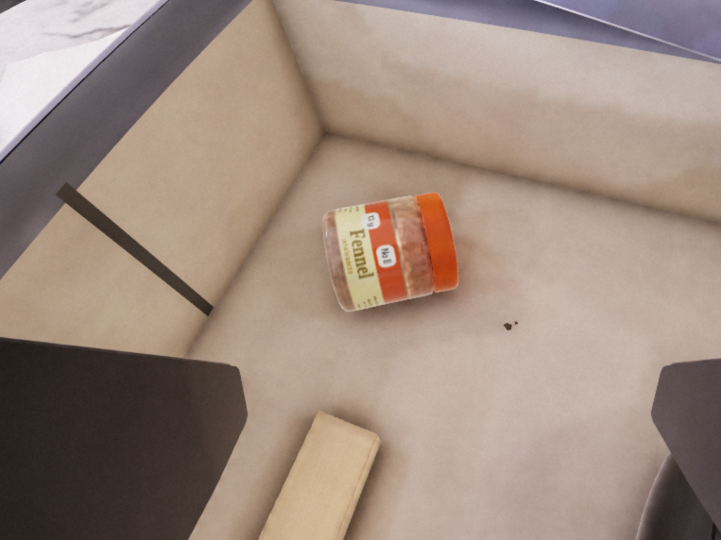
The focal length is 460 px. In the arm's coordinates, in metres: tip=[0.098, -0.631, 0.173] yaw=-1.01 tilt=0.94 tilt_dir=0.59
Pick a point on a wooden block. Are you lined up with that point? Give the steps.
Wooden block: at (331, 460)
Where the gripper would land if it went straight down: (448, 455)
Offset right in the picture ≈ -0.043 m
Offset up in the picture ≈ -0.003 m
Picture right, in the arm's axes = (cos(yaw), sin(yaw)) = (cos(-1.01), sin(-1.01)) = (0.532, -0.847)
Picture up, in the arm's axes = (-sin(yaw), cos(yaw)) = (0.847, 0.532)
Move = offset right × picture right + offset up × picture up = -0.043 × (0.532, -0.847) + (-0.003) × (0.847, 0.532) = (-0.025, 0.035) m
Goal = tip + move = (0.098, -0.631) + (-0.025, 0.035) = (0.073, -0.596) m
Length of the move = √((-0.025)² + 0.035²) = 0.043 m
Lined up (within 0.02 m)? 0.043 ≥ 0.02, so no
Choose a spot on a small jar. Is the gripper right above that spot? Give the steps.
Small jar: at (371, 263)
Where the gripper would land if it went straight down: (448, 455)
Offset right in the picture ≈ -0.029 m
Offset up in the picture ≈ 0.064 m
Picture right, in the arm's axes = (cos(yaw), sin(yaw)) = (cos(-1.01), sin(-1.01)) = (0.532, -0.847)
Picture up, in the arm's axes = (-sin(yaw), cos(yaw)) = (0.847, 0.532)
Move = offset right × picture right + offset up × picture up = -0.029 × (0.532, -0.847) + 0.064 × (0.847, 0.532) = (0.039, 0.059) m
Goal = tip + move = (0.098, -0.631) + (0.039, 0.059) = (0.137, -0.572) m
Length of the move = √(0.039² + 0.059²) = 0.071 m
Lined up (within 0.02 m)? 0.071 ≥ 0.02, so no
